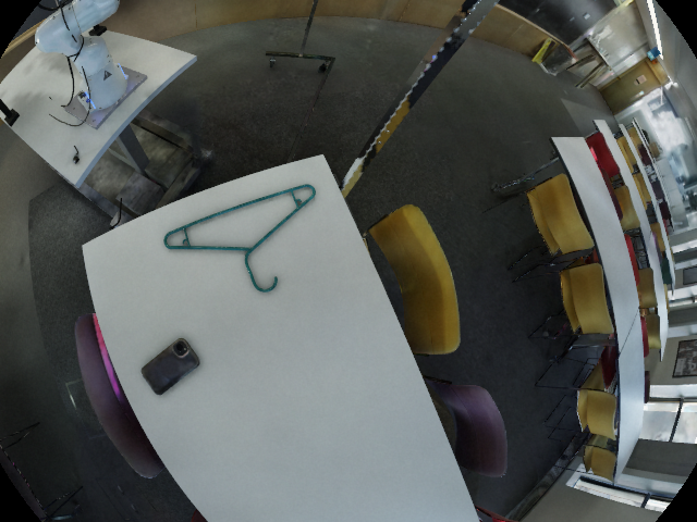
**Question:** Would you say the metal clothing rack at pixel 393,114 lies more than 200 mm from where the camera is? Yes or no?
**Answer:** Yes

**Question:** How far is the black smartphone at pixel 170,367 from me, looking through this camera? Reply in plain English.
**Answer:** About 526 mm.

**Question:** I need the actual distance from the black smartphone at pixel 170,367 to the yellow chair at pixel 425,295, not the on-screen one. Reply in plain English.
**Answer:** It comes to 778 mm.

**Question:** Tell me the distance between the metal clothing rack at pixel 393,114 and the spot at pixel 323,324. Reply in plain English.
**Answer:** About 493 mm.

